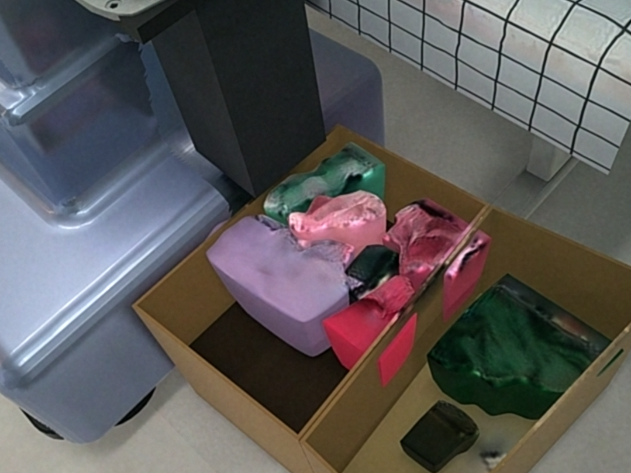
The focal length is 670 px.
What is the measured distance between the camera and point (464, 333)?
90.0 cm

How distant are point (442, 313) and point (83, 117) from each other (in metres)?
0.571

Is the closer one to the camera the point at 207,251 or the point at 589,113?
the point at 589,113

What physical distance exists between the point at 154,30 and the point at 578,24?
385mm

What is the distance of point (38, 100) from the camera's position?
2.749 feet

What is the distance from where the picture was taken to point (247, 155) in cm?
87.6

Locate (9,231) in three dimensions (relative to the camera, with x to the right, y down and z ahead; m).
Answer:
(-0.446, -0.007, 0.969)

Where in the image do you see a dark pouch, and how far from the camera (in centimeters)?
(429, 441), 89.6 centimeters

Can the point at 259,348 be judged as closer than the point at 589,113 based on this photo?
No

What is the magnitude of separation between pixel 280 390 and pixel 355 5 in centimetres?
54.5

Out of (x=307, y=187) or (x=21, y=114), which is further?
(x=307, y=187)

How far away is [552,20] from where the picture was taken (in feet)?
1.989

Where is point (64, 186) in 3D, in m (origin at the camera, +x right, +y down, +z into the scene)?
(-0.352, -0.070, 0.935)

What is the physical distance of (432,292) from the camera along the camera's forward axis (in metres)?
0.888

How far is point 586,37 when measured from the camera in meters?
0.591

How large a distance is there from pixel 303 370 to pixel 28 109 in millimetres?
524

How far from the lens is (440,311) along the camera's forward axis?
0.970 meters

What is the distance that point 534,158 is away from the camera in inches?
50.25
